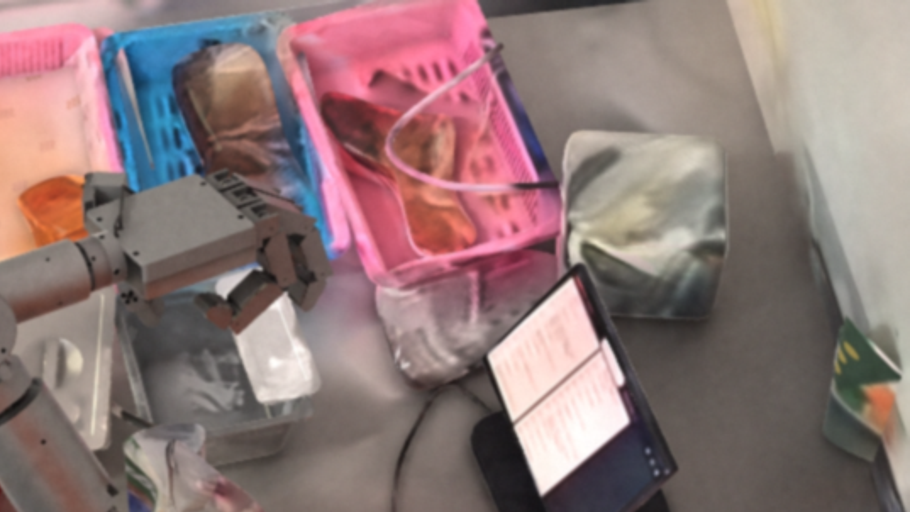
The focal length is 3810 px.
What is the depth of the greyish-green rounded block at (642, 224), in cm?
360.1
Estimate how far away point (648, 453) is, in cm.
331.2
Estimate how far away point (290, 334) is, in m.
3.45
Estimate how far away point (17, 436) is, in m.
2.88
